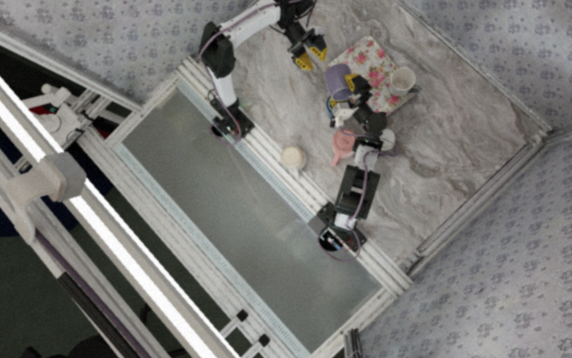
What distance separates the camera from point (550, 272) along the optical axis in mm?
670

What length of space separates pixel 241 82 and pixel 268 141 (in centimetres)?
26.5

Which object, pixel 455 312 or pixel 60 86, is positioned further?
pixel 60 86

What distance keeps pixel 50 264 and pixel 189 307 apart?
0.173m

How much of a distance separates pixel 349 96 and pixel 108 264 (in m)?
1.932

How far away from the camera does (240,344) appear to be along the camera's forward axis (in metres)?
2.064

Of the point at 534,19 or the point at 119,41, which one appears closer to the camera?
the point at 534,19

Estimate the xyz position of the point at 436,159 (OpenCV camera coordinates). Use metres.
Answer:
(0.549, -0.070, 1.256)

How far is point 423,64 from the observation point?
4.250ft

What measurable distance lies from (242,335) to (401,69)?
1710 millimetres

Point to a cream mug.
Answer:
(288, 156)

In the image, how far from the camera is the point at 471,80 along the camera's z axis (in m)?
1.265

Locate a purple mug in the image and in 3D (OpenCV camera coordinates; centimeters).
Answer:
(341, 85), at (17.3, -28.6, 107.1)

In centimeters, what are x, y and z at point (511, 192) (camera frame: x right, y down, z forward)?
(78.2, 4.7, 119.6)

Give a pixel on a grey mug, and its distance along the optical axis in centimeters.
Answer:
(406, 78), 125.4 centimeters

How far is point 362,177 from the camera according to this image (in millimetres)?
913

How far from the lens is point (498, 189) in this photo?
49.98 inches

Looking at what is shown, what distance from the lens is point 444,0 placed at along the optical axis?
3.886 feet

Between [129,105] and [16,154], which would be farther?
[16,154]

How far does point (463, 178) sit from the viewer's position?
1.236 m
